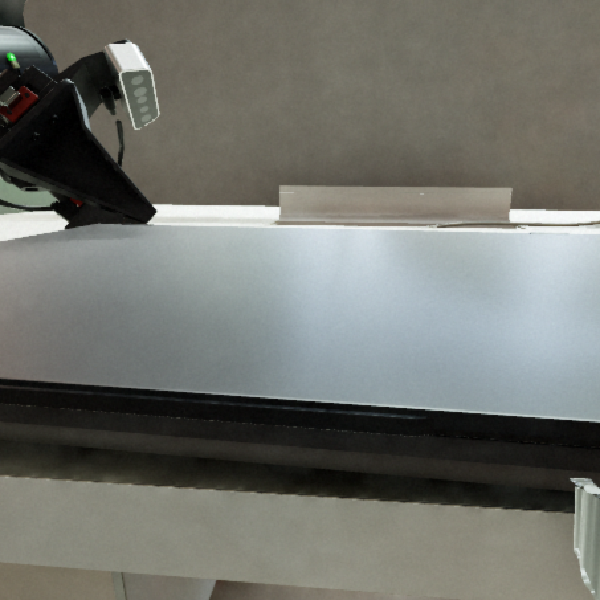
fingertips to the black laptop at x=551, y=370, full move in tool frame pls
Use cm. Answer in JSON. Count right and up and forward as positive.
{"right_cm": 5.2, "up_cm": 1.9, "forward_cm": 2.6}
How far must I push the gripper forward so the fingertips line up with the surface at x=276, y=530? Use cm. Answer in JSON.
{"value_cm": 2.8}
Gripper needs to go left or right to reach the surface at x=347, y=345? Answer in JSON.
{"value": "right"}
Ignoring left-right and up-down, how far ahead of the fingers along the gripper's pointing direction is the surface at x=347, y=345? Use cm. Answer in JSON.
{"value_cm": 3.9}
